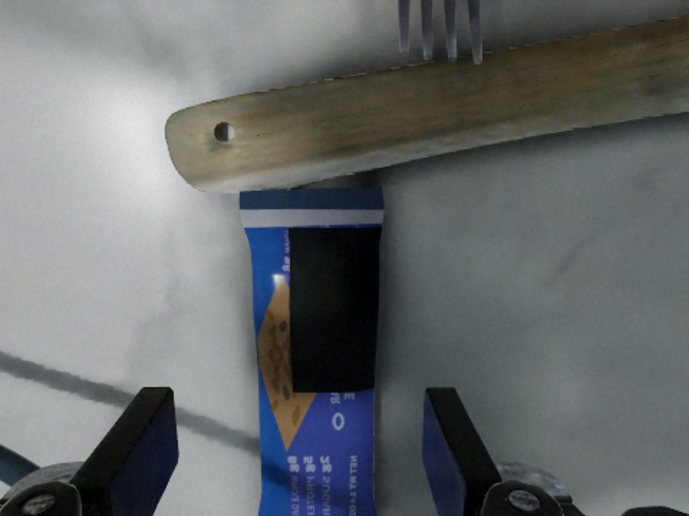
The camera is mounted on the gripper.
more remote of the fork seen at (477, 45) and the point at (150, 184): point at (150, 184)
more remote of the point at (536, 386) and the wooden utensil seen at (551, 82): point at (536, 386)
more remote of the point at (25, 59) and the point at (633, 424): point at (633, 424)
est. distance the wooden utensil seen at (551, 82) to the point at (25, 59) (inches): 7.0
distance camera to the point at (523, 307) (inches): 7.6
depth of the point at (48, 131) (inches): 6.9
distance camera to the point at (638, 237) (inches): 7.4
